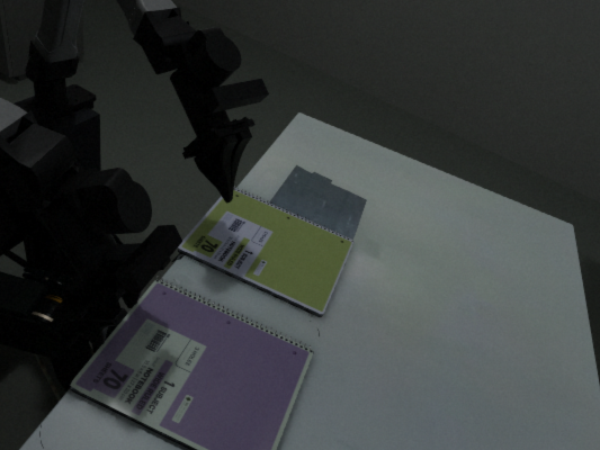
Find the depth of the purple notebook located at (206,366). Answer in a sentence. Answer: Seen from the camera, the purple notebook located at (206,366) lies at a depth of 651 mm.
What is the distance between the camera and point (184,145)? Answer in a sentence. Answer: The camera is separated from point (184,145) by 2290 mm.
Point (122,159) and the green notebook located at (275,255): which of them is farther from the lens? Answer in a sentence. Answer: Of point (122,159) and the green notebook located at (275,255), the more remote from the camera is point (122,159).
